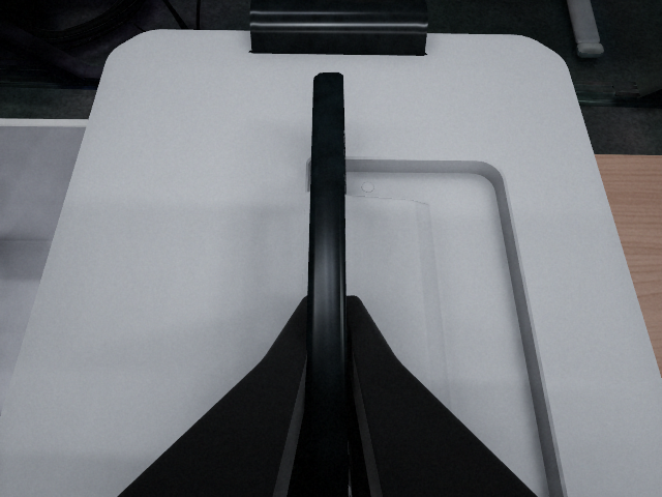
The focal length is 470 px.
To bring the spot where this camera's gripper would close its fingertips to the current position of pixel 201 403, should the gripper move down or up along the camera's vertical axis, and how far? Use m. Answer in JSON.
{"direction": "down", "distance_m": 0.023}

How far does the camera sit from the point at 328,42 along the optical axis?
0.173 metres

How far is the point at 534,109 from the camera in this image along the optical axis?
16.5 centimetres

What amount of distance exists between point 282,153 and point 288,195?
0.64 inches

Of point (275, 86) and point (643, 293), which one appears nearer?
point (275, 86)

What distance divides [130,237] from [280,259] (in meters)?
0.046

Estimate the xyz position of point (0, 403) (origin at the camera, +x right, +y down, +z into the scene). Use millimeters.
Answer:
(-220, 103, 311)

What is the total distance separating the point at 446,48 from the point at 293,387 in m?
0.153

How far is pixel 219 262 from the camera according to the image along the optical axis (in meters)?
0.137

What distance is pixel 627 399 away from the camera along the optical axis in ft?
0.399

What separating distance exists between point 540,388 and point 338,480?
0.074 metres

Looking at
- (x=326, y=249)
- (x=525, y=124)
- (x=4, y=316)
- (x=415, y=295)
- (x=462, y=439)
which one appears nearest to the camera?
(x=462, y=439)

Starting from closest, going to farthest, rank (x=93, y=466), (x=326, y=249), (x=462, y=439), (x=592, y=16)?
1. (x=462, y=439)
2. (x=326, y=249)
3. (x=93, y=466)
4. (x=592, y=16)

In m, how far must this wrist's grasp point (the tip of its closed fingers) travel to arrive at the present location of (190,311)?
0.041

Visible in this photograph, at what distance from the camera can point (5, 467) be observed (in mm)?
113

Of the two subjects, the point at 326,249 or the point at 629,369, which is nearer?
the point at 326,249

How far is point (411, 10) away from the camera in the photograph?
17.1 centimetres

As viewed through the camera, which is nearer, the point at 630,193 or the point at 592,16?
the point at 630,193

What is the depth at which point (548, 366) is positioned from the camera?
0.125m

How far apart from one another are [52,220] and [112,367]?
262 mm

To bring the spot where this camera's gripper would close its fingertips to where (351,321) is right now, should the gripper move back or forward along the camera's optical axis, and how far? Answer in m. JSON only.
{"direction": "back", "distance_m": 0.021}

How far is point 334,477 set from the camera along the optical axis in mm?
74

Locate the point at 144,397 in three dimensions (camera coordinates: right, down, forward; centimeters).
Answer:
(-4.8, 3.8, 12.0)

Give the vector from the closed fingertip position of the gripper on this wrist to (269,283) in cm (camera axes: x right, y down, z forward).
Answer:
(-1.8, -0.7, 1.6)

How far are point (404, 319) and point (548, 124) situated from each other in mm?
88

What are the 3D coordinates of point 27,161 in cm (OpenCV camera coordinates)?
(-18.2, -5.2, 27.9)

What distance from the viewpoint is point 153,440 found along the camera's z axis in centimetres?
11.6
